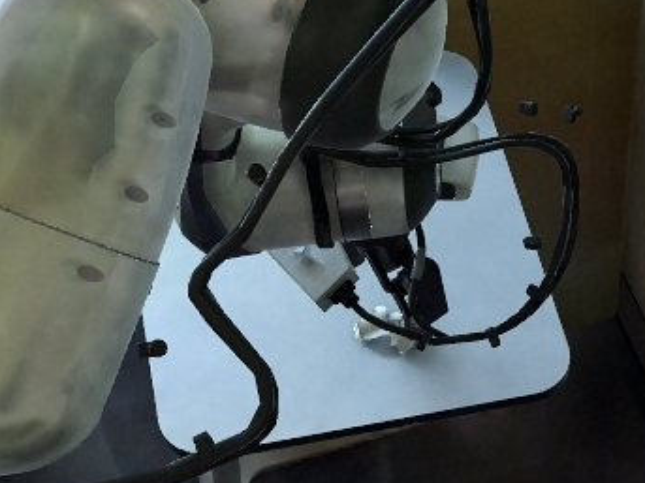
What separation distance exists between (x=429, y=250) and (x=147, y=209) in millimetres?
866

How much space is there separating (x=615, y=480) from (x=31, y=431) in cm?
149.1

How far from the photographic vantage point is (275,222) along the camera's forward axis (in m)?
1.076

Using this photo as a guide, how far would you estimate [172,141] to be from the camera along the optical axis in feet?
2.047

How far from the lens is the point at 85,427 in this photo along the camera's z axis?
0.634m

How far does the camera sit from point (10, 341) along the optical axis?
597mm

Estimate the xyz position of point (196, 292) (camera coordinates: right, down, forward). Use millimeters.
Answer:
(-46, 19, 601)

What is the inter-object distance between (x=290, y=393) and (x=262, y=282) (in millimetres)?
123

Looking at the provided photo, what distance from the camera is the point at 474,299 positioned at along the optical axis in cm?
143.3

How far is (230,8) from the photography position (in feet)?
2.205

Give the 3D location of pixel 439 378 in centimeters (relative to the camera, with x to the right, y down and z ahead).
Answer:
(9.9, 11.7, 138.5)

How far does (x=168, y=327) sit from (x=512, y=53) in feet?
1.708

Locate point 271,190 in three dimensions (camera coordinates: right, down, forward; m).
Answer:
(-0.019, -0.019, 0.605)

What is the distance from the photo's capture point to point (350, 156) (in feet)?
3.453

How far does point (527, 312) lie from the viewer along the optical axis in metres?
1.161

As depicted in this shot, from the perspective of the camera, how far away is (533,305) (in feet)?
3.795
